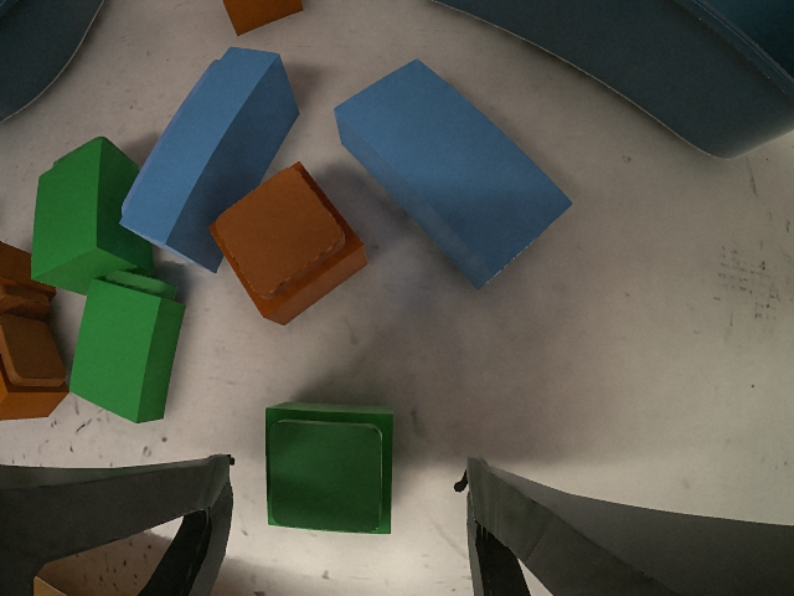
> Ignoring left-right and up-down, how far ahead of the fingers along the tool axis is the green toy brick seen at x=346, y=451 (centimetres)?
Around 0.6 centimetres to go.
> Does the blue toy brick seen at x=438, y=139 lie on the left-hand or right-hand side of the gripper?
Right, no doubt.
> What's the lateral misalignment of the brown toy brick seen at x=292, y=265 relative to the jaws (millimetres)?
Just about 14 millimetres to the left.
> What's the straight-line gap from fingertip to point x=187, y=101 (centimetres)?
Distance is 11.6 centimetres.
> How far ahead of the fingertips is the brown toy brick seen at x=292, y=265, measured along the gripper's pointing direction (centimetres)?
1.8 centimetres along the approach axis.
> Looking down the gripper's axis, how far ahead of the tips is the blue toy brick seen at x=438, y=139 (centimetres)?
2.8 centimetres along the approach axis.
